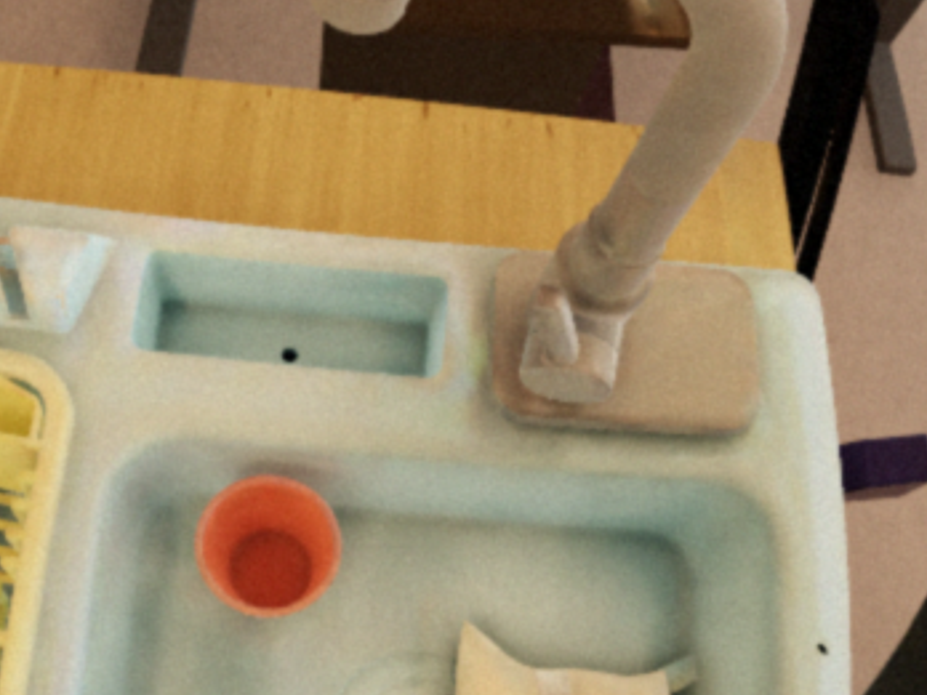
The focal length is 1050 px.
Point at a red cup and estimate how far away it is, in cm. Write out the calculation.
Pixel: (270, 539)
Edge pixels: (217, 495), (319, 597)
Span in pixels = sqrt((319 - 217)**2 + (597 - 495)**2) = 144 px
Real span ~ 4.2 cm
Distance from the camera = focal length * real span / span in pixels = 1050 * 4.2 / 144 = 30.6 cm
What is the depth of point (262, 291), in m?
0.344
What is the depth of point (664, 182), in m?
0.221
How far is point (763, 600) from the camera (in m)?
0.288
